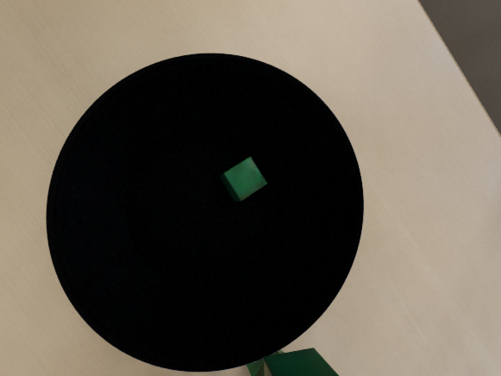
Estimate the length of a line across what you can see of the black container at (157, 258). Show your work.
Actual size ≈ 13.0 cm
Opposite edges: (90, 326), (319, 97)
Size in the image = √((319 - 90)² + (326 - 97)²) = 324 px
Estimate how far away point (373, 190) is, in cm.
23.3
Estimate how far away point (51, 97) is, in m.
0.180
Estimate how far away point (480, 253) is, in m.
0.254
